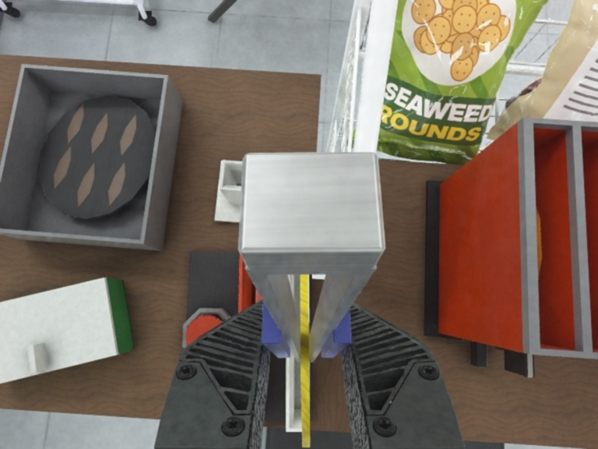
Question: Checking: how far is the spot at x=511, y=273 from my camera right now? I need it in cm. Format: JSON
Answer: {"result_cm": 30.4}

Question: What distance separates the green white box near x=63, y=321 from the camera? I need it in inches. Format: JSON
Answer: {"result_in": 16.2}

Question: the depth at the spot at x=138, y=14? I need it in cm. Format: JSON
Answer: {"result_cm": 152.4}

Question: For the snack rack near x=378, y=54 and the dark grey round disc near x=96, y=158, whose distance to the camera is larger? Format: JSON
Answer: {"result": "dark grey round disc"}

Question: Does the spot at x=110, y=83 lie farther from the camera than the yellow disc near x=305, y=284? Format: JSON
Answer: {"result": true}

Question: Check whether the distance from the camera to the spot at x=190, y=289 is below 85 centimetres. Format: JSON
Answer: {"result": true}

